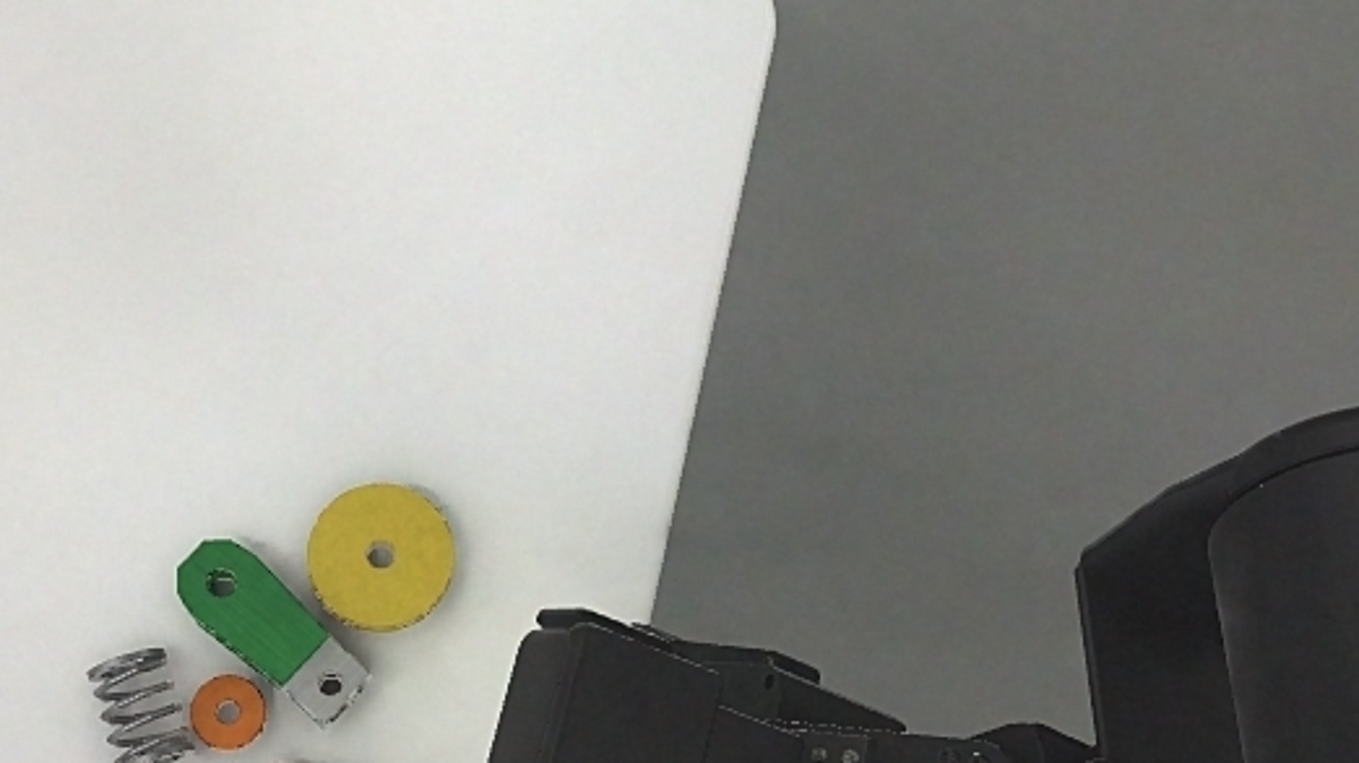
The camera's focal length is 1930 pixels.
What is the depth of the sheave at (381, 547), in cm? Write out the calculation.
Actual size ≈ 5.8 cm
Endpoints: (381, 482), (381, 632)
Apparent size = 632 − 482 = 150 px
Depth = focal length × actual size ÷ apparent size = 1930 × 5.8 ÷ 150 = 74.6 cm
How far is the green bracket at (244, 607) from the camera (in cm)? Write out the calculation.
Actual size ≈ 8.2 cm
Endpoints: (190, 553), (345, 709)
Apparent size = √((345 − 190)² + (709 − 553)²) = 220 px
Depth = focal length × actual size ÷ apparent size = 1930 × 8.2 ÷ 220 = 71.9 cm
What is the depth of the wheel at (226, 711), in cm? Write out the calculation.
Actual size ≈ 2.8 cm
Endpoints: (200, 685), (254, 739)
Apparent size = √((254 − 200)² + (739 − 685)²) = 76 px
Depth = focal length × actual size ÷ apparent size = 1930 × 2.8 ÷ 76 = 71.1 cm
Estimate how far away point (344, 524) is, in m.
0.732
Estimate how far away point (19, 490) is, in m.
0.738
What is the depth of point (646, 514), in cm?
75.8
